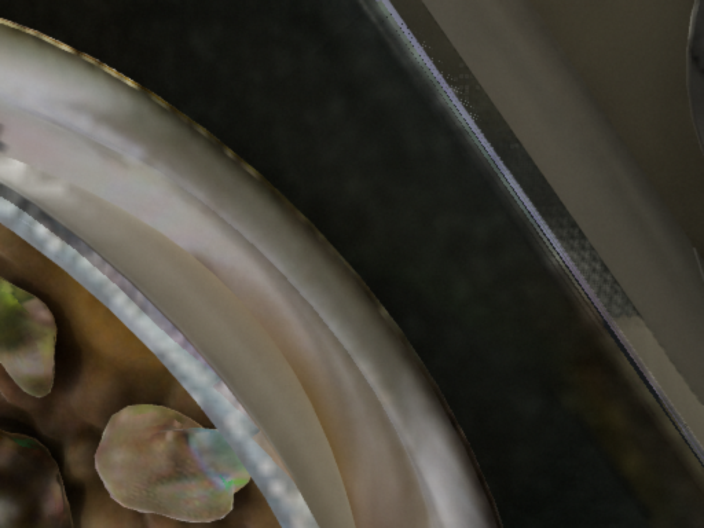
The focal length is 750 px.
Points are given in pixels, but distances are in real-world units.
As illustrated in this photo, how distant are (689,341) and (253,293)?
354 mm

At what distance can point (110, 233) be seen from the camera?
8.6cm

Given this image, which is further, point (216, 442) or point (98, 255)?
point (216, 442)

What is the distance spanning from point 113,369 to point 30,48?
0.059 metres

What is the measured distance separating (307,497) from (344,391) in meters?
0.059

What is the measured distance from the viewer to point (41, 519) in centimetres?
12.9

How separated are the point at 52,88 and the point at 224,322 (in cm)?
3.4

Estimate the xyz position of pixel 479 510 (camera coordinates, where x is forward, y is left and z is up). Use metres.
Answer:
(0.087, -0.015, -0.029)

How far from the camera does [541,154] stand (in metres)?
0.361

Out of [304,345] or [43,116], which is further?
[304,345]

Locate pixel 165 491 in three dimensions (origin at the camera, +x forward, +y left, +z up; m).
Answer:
(0.121, 0.030, -0.037)

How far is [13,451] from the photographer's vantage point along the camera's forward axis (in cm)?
13.0

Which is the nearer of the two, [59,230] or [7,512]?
[59,230]

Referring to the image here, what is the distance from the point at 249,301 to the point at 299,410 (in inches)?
1.97

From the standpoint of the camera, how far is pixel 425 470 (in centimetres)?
8.9

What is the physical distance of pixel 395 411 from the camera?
0.288 feet

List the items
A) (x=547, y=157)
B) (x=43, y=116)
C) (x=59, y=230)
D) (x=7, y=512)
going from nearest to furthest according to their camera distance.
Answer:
(x=59, y=230), (x=43, y=116), (x=7, y=512), (x=547, y=157)

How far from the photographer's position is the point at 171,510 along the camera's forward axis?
12.3 centimetres

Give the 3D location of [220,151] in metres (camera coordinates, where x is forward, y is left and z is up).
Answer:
(0.082, 0.014, 0.012)

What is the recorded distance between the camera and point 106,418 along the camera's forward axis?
0.130 m

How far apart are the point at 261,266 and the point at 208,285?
0.032m

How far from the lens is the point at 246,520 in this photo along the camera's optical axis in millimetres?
129

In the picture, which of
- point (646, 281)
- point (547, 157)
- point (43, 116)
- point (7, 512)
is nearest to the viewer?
point (43, 116)
